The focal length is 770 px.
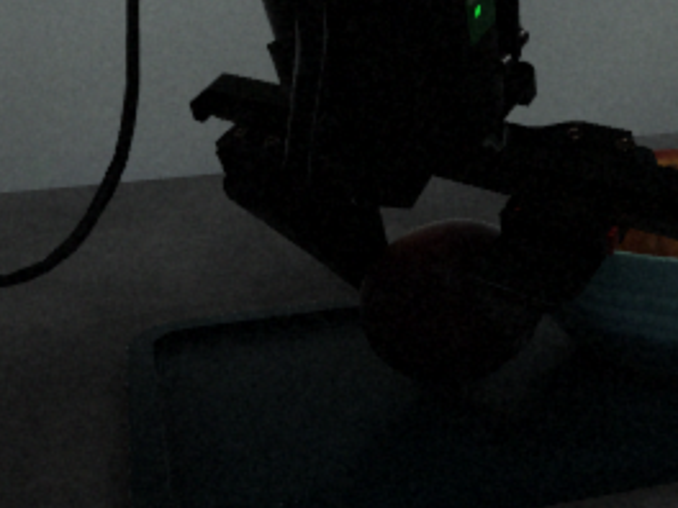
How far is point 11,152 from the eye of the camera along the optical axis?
66.0 cm

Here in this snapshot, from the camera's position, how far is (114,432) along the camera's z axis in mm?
282

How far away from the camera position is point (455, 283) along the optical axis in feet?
0.848

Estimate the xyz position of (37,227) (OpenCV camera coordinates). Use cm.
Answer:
(-22.3, -2.0, 55.5)

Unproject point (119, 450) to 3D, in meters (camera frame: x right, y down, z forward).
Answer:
(-0.080, 0.071, 0.271)

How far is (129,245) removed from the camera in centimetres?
50.6

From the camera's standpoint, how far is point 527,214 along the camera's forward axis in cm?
21.1

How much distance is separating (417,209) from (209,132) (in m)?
0.232

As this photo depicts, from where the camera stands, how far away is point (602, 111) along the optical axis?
0.795 m

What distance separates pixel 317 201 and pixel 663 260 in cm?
11.7

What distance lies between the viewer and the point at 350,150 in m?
0.206

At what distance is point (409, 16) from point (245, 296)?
0.257 m

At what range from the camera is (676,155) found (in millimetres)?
321

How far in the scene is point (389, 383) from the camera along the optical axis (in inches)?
12.08

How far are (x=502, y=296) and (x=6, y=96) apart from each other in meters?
0.565

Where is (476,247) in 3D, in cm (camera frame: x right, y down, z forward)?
(4.7, -0.2, 26.5)

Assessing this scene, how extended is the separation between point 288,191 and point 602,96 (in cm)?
61.8
